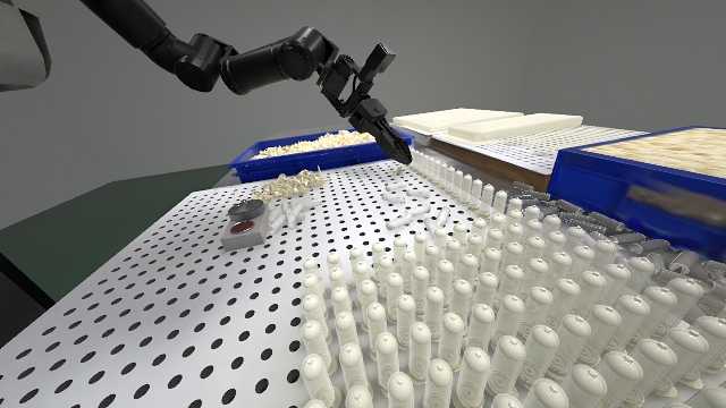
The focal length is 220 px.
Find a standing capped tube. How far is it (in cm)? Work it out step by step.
Pixel: (473, 206)
Endpoints: (473, 211), (476, 179)
Size in the image = √((476 − 473)² + (211 − 179)²) = 32 px
Real size ≈ 5.5 cm
Distance = focal length × real size ÷ size in the image = 220 × 5.5 ÷ 32 = 37.8 cm
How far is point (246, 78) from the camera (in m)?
0.509
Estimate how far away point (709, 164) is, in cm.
31.6
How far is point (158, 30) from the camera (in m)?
0.447
